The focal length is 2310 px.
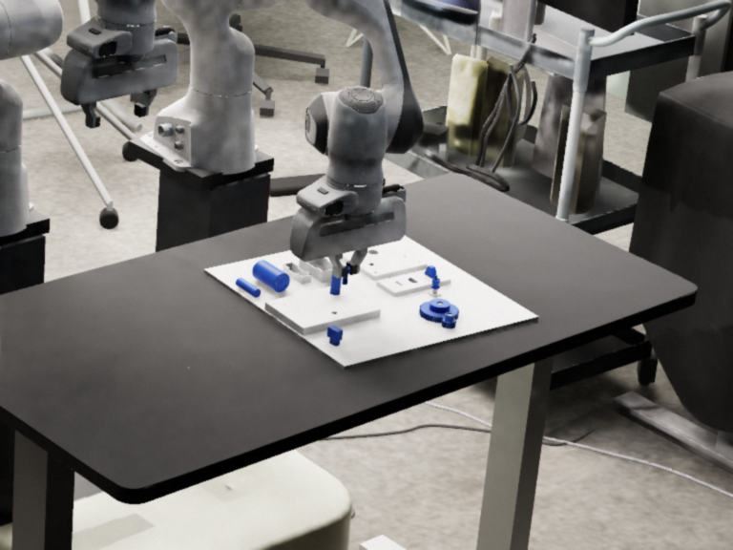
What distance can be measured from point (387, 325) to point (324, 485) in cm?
65.6

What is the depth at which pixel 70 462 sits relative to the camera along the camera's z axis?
316.1 centimetres

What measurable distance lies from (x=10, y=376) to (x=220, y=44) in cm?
87.4

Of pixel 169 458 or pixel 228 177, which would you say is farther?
pixel 228 177

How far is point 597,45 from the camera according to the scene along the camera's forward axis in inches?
182.44

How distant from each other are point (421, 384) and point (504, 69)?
1.847 metres

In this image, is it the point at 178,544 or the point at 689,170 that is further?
the point at 689,170

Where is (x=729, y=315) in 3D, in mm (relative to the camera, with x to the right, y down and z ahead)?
(751, 84, 4779)

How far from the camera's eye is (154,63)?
136.17 inches

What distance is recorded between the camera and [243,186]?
4.095 m

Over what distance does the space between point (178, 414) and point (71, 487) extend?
0.211 meters

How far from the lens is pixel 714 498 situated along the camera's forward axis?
484.6 centimetres

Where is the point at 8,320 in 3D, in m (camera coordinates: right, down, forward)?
(-0.543, 0.069, 3.504)

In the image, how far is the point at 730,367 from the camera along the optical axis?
189.23 inches

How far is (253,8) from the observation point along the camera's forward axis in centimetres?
399.1

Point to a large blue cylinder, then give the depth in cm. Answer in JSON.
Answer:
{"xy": [258, 272], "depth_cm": 367.7}

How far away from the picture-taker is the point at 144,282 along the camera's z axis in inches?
144.52

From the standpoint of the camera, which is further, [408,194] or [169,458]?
[408,194]
